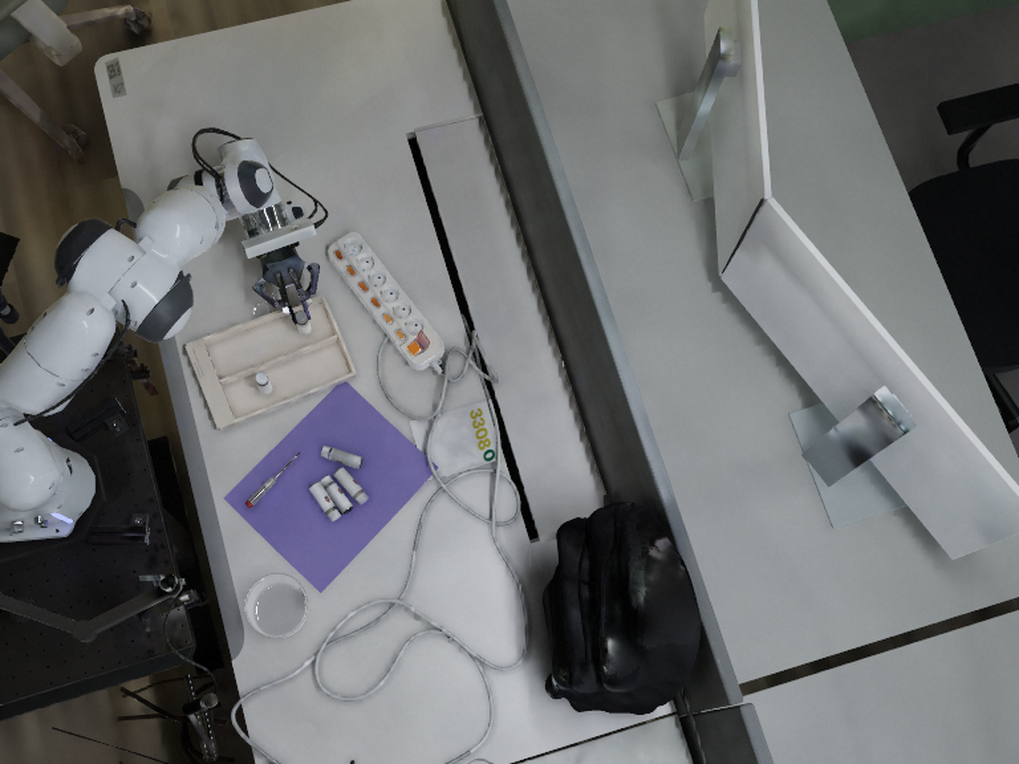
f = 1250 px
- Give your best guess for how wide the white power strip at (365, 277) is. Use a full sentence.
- To grasp the white power strip at (365, 277), the gripper must open about 0.08 m.
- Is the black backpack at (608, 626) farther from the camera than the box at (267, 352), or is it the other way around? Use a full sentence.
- Out of the black backpack at (608, 626) and the box at (267, 352), the one further from the camera is the box.
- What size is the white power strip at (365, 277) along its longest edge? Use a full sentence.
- Along its longest axis, the white power strip at (365, 277) measures 0.34 m.
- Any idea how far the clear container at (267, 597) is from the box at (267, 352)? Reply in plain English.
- Straight-line distance, the clear container at (267, 597) to the box at (267, 352): 0.47 m.
